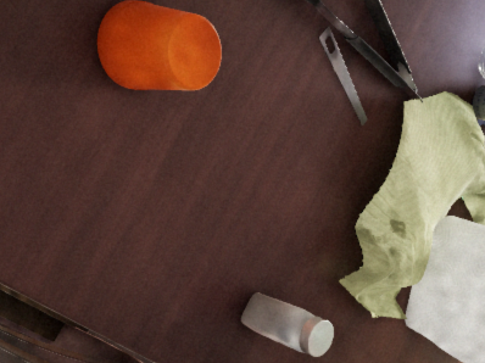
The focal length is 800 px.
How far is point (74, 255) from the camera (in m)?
0.730
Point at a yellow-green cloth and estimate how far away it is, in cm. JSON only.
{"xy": [427, 155], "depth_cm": 103.1}
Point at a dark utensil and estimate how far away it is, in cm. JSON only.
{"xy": [392, 48], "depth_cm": 98.5}
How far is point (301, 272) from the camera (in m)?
0.979
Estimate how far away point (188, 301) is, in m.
0.850
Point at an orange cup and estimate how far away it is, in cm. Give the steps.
Pixel: (133, 32)
Edges: (97, 45), (220, 45)
Span in pixels = 220 - 97 = 123 px
Real span ≈ 10.6 cm
Depth = focal length * real span / span in pixels = 800 * 10.6 / 123 = 68.9 cm
